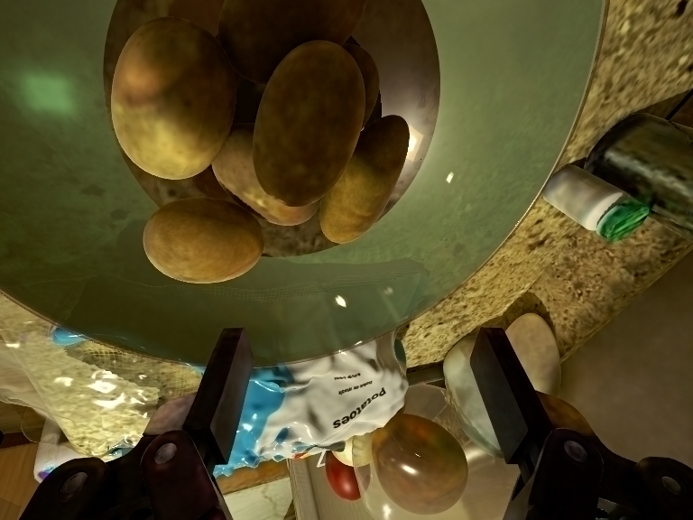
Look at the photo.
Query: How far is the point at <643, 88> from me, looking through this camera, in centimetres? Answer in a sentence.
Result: Relative to the camera, the point at <643, 88> sits at a depth of 31.1 cm.
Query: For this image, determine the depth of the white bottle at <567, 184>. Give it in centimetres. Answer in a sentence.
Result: From the viewpoint of this photo, the white bottle at <567, 184> is 33.4 cm away.
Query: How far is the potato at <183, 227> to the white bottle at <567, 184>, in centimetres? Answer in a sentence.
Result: Between the potato at <183, 227> and the white bottle at <567, 184>, the distance is 36.5 cm.
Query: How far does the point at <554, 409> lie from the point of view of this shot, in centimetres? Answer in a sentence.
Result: The distance from the camera to the point at <554, 409> comes out to 9.2 cm.
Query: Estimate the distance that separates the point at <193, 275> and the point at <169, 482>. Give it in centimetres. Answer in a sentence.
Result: The point at <193, 275> and the point at <169, 482> sit about 12.4 cm from each other.
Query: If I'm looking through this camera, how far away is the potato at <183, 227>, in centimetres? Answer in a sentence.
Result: The camera sees the potato at <183, 227> at a depth of 16.7 cm.
